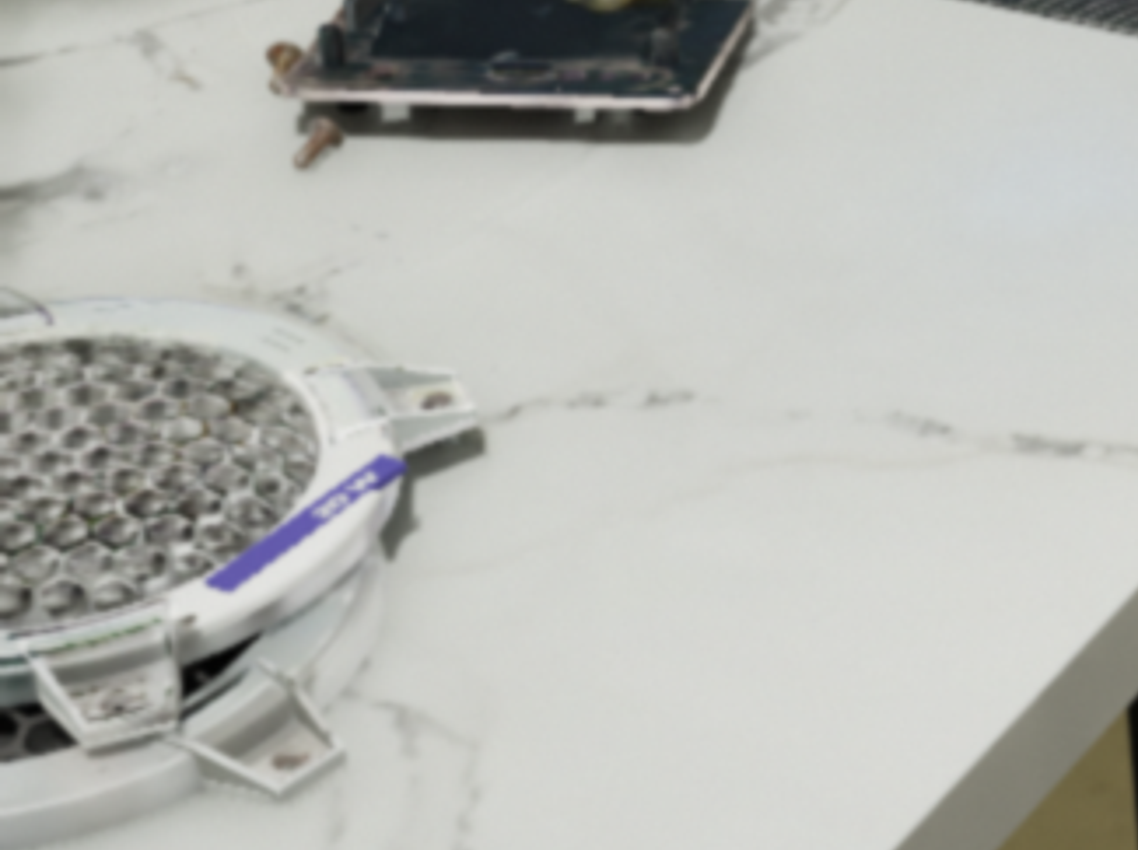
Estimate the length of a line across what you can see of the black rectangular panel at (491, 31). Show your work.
Actual size: about 7.4 cm
Edge pixels: (315, 31), (741, 31)
Size in pixels = 741 - 315 = 426 px
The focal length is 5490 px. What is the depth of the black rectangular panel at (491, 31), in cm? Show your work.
Depth = focal length * actual size / size in pixels = 5490 * 7.4 / 426 = 95.4 cm
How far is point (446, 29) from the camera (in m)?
0.972
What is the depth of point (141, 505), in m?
0.844
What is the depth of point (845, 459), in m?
0.859
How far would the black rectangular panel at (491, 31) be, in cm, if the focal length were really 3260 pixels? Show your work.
Depth = focal length * actual size / size in pixels = 3260 * 7.4 / 426 = 56.6 cm
